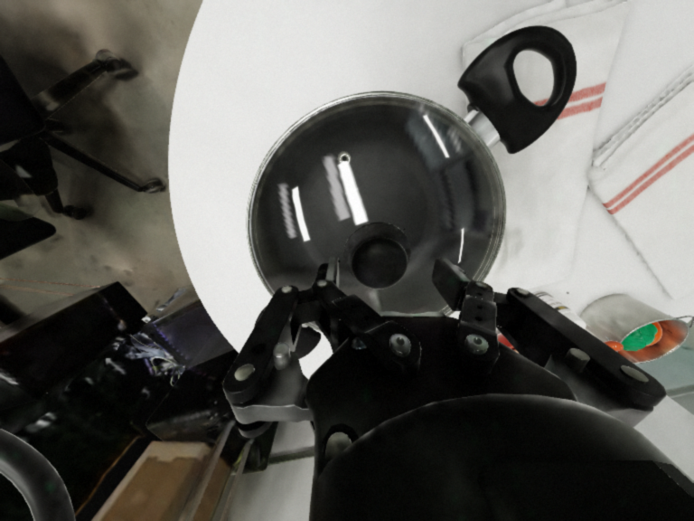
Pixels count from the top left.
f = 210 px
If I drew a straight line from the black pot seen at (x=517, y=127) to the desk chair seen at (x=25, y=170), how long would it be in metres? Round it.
Roughly 1.29 metres.
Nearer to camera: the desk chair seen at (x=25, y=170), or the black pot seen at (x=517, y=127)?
The black pot.
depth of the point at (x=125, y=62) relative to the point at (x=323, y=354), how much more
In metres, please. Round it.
Roughly 0.34 metres.
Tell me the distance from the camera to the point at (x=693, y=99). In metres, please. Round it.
Roughly 0.24 metres.
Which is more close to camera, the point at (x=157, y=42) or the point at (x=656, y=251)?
The point at (x=656, y=251).
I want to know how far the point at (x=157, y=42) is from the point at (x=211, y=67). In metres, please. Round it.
Roughly 0.90 metres.
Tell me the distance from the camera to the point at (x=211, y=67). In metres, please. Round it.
Roughly 0.24 metres.
